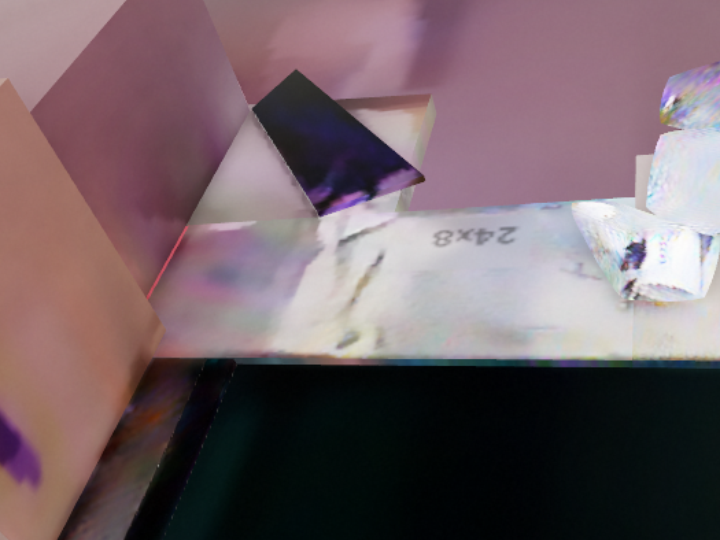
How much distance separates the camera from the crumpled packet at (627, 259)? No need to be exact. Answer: 73 centimeters.
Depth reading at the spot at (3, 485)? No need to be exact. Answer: 65 centimeters.
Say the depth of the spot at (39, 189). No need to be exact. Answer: 69 centimeters.
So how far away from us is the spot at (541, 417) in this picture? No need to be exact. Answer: 67 centimeters.
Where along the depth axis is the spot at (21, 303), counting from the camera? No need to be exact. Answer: 67 centimeters.
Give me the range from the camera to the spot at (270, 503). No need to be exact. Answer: 68 centimeters.
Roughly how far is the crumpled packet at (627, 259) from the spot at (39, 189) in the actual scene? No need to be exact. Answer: 50 centimeters.
